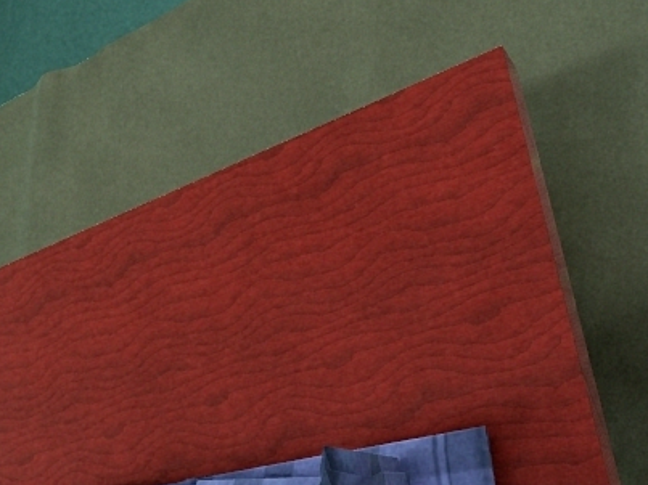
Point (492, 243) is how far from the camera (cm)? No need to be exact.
26
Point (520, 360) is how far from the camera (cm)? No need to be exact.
24
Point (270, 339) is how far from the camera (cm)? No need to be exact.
30
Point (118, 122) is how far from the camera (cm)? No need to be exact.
53
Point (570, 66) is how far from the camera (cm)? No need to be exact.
34
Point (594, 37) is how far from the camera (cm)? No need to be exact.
34
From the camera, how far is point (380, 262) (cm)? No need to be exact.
28
